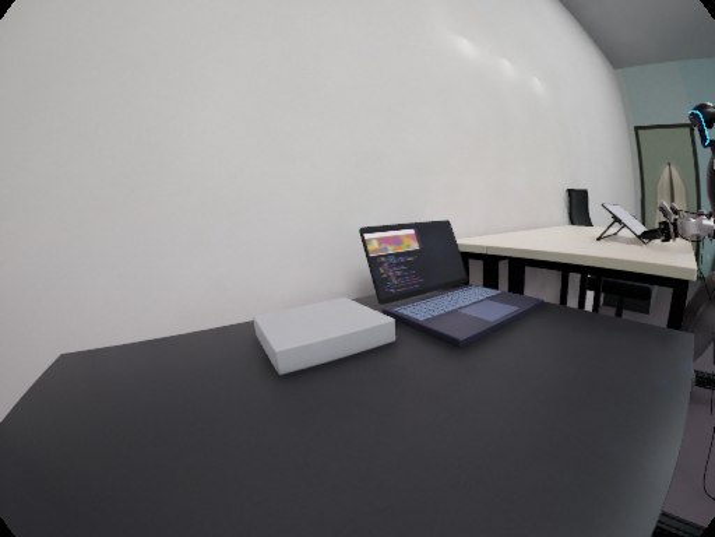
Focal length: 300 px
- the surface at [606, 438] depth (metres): 0.200
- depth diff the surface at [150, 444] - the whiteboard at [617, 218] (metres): -0.416
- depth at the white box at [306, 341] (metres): 0.452
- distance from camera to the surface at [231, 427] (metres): 0.306
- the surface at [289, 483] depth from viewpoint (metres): 0.224
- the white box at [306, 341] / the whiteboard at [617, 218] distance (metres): 0.947
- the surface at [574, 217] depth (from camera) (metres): 1.562
